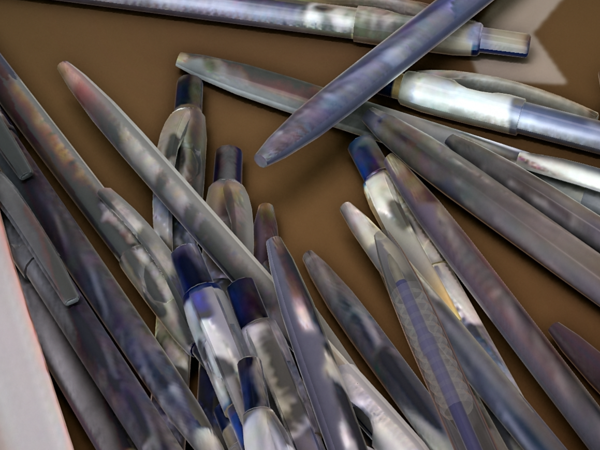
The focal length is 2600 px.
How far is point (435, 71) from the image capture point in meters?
0.628

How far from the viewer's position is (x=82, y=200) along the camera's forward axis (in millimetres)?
595

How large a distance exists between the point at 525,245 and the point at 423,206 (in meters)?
0.025

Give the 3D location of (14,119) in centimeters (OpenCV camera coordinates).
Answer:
(-6.7, -2.5, 61.4)

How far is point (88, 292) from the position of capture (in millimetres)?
578

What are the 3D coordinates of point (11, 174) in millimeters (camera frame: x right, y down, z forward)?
(-67, -12, 601)

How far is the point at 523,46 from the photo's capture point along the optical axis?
635mm

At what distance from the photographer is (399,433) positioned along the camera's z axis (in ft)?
1.784

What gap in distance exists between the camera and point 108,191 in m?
0.591

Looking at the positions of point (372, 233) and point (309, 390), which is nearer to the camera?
point (309, 390)

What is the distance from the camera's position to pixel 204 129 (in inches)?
24.26

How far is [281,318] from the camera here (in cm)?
56.4

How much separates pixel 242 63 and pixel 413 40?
4.3 centimetres

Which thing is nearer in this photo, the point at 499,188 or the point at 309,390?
the point at 309,390

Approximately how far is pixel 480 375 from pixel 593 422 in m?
0.026

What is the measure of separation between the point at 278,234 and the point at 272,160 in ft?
0.063
